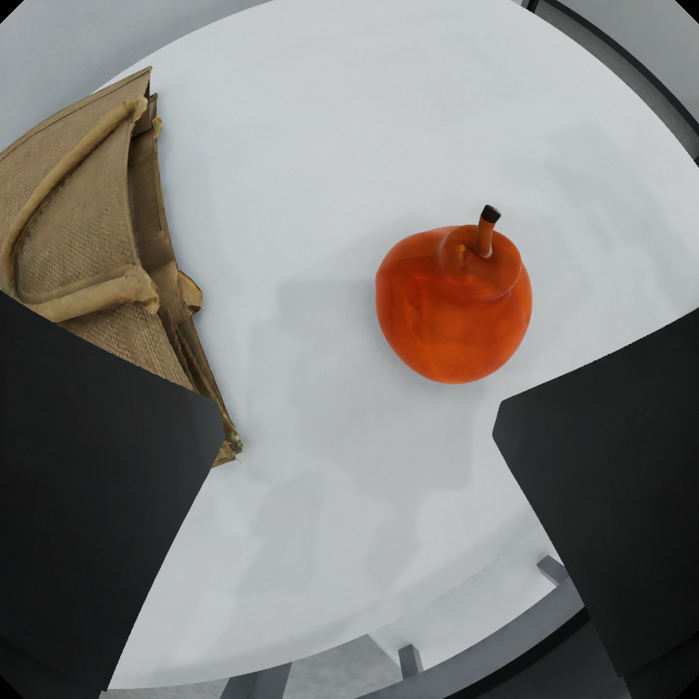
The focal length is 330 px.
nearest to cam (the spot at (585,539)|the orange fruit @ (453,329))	The spot at (585,539)
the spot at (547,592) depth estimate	57.6cm
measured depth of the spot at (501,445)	7.6cm
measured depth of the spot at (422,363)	14.8cm
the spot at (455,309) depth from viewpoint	12.6cm
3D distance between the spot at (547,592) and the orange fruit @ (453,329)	90.6cm
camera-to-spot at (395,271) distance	13.8cm
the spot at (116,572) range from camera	3.3cm
